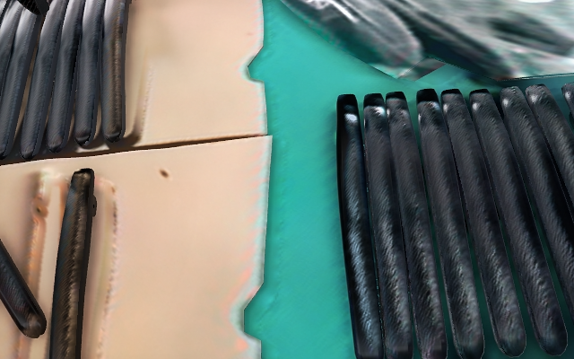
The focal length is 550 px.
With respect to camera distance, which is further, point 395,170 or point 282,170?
point 282,170

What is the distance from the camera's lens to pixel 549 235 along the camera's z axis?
0.434m

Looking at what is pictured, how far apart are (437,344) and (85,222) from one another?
31.2 centimetres

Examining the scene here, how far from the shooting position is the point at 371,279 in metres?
0.437

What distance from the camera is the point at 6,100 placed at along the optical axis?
0.577m

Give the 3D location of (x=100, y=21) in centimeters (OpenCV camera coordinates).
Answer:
(-20.6, -17.5, 61.0)

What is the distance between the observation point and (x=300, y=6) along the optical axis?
0.593 m

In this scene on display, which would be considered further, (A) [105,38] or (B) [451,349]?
(A) [105,38]

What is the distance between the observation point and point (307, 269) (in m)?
0.461

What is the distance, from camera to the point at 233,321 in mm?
445

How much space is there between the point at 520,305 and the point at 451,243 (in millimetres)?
69

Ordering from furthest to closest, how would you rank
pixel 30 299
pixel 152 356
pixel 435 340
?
pixel 30 299
pixel 152 356
pixel 435 340

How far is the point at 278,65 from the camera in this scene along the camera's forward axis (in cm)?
57.0

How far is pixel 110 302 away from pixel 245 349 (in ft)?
0.410

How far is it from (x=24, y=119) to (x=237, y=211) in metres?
0.253

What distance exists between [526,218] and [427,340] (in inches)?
5.00

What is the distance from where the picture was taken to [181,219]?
1.622 feet

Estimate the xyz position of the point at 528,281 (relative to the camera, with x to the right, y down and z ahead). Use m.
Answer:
(0.184, 0.078, 0.420)

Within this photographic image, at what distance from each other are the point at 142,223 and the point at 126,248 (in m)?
0.026

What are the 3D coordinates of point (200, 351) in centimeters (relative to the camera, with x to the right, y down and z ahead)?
(-6.9, 13.6, 43.7)

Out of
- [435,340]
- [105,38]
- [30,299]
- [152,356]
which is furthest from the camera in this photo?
[105,38]

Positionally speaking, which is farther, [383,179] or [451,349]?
[383,179]

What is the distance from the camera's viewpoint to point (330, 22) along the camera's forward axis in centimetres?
57.3
